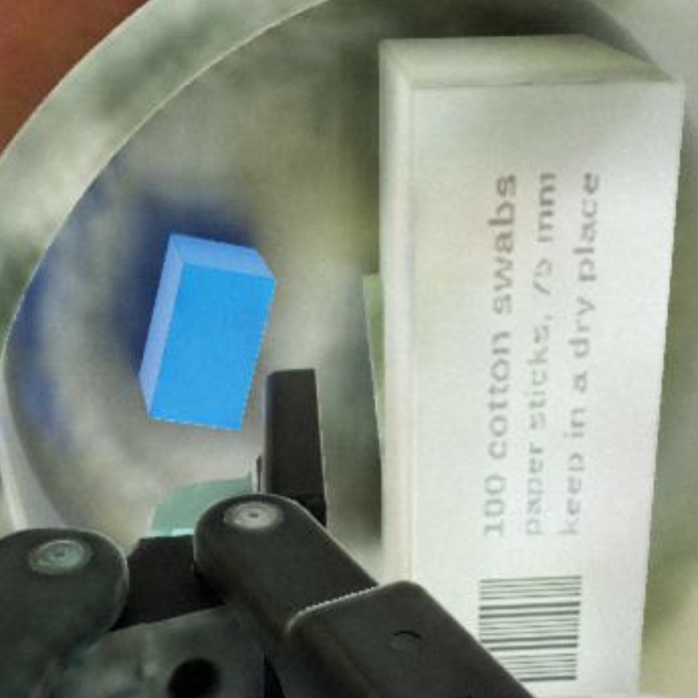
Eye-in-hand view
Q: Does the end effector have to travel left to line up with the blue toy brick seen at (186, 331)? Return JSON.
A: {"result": true}
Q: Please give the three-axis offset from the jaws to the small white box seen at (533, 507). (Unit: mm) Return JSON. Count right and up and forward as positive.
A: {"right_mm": 5, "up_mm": -19, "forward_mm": 6}
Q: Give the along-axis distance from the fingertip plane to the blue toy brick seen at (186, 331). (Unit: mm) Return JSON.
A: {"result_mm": 38}
